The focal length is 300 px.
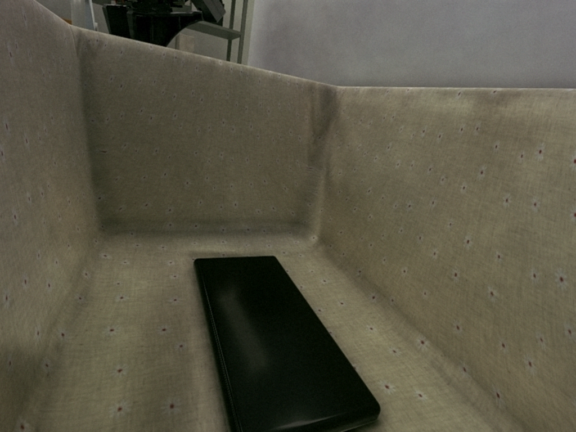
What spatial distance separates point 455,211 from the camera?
193 mm

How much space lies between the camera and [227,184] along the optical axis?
0.318 meters

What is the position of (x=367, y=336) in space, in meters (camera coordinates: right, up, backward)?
(0.055, -0.083, -0.211)

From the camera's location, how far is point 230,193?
1.057 ft

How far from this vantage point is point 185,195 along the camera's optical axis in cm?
30.5

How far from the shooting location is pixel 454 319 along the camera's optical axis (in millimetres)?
186

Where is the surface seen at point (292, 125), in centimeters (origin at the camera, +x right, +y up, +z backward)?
(0.5, 9.7, -32.5)

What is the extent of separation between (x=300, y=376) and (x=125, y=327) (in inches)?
4.24

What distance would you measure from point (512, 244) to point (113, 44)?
1.026 feet

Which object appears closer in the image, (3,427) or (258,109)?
(3,427)

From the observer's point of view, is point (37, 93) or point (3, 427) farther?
point (37, 93)

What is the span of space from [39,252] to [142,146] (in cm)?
15.5

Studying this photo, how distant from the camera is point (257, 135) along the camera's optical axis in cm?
31.5

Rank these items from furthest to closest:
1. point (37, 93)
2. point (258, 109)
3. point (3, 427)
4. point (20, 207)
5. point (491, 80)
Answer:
point (258, 109) > point (491, 80) > point (37, 93) > point (20, 207) > point (3, 427)

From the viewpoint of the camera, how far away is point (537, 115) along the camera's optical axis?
0.155 m

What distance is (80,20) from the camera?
735 mm

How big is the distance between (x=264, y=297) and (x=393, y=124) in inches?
6.72
